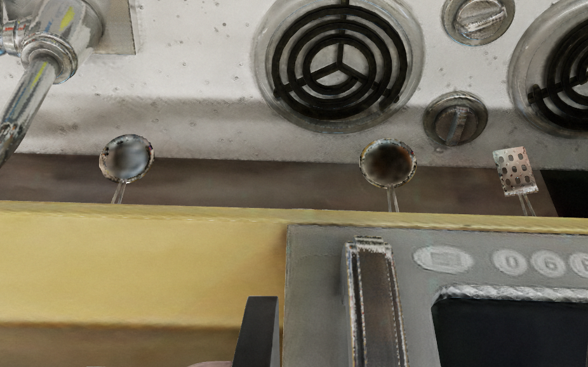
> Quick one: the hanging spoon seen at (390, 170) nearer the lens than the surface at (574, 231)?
no
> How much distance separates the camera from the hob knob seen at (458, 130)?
about 54.3 centimetres
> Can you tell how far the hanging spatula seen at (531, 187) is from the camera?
about 48.4 centimetres
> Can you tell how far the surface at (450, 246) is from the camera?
about 29.6 centimetres
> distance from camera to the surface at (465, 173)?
about 58.7 centimetres
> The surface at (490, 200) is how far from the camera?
about 56.1 centimetres
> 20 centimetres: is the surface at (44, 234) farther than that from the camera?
yes
